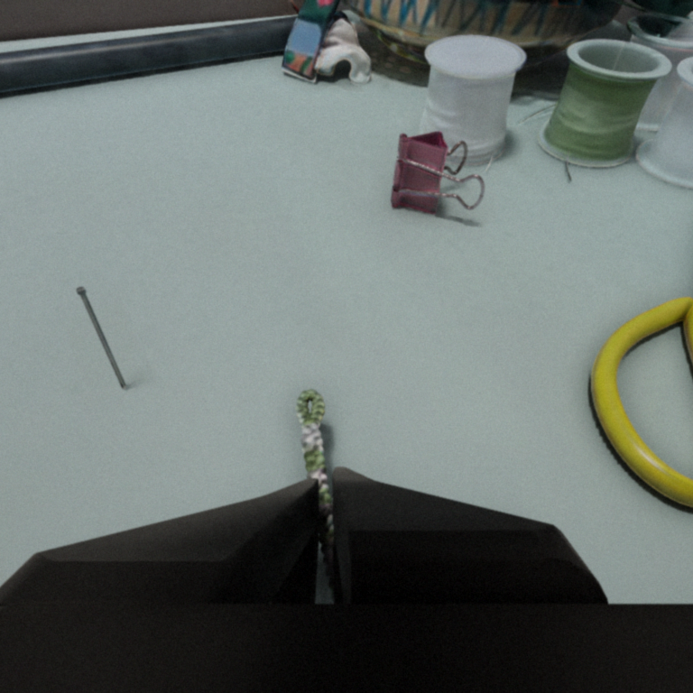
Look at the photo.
how far left or right do the fingers have to go to be in line with the pink binder clip at pixel [429, 147]
No need to be exact. Should be 4 cm right.
Tell me the sideways offset of the white thread spool at pixel [479, 66] relative to the end effector. No need to be exact. 7 cm right, roughly.
How far apart sideways are the gripper tips and the crumpled multicolour fabric at pixel [294, 63], and in what direction? No need to be exact. Maybe 3 cm left.
